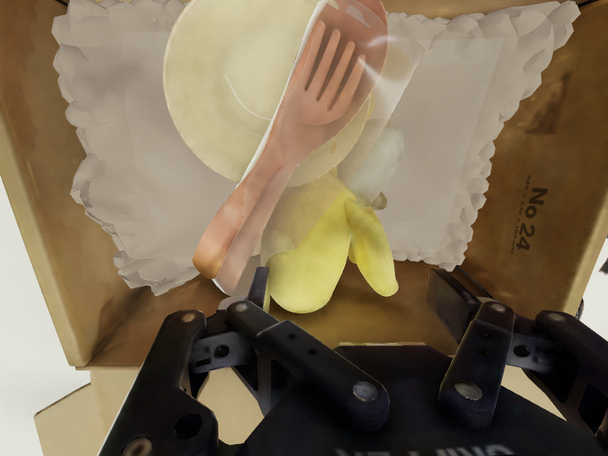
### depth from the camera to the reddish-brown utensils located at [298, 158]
The depth is 0.121 metres.

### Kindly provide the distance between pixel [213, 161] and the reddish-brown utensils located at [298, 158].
They're about 0.043 metres apart.

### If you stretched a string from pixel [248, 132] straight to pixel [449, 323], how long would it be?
About 0.137 metres, straight-line.

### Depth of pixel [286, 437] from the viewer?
That's 0.067 metres.

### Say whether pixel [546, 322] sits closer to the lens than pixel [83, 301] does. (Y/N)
Y

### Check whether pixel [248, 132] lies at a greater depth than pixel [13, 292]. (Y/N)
N

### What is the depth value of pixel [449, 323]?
Pixel [449, 323] sits about 0.138 metres away.

